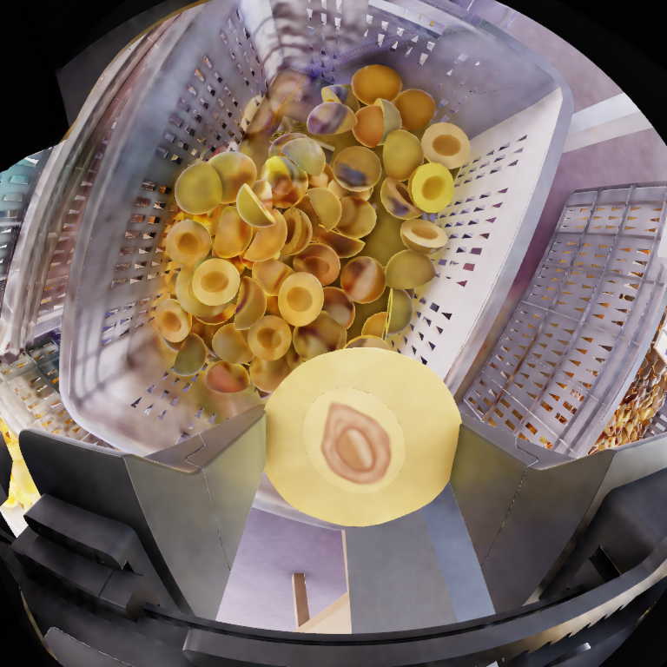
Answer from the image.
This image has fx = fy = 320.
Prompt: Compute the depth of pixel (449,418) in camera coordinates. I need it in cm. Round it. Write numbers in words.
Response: nine centimetres

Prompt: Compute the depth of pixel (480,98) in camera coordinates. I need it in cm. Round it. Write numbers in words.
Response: twenty-eight centimetres

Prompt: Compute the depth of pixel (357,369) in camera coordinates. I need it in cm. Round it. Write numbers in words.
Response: nine centimetres

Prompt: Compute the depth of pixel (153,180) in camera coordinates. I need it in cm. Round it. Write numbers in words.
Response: twenty-six centimetres

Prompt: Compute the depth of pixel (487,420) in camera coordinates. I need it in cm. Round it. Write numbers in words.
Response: forty-six centimetres

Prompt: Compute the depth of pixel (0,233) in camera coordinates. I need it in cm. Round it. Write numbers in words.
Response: eighteen centimetres

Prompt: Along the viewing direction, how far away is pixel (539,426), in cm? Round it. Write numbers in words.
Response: thirty-five centimetres

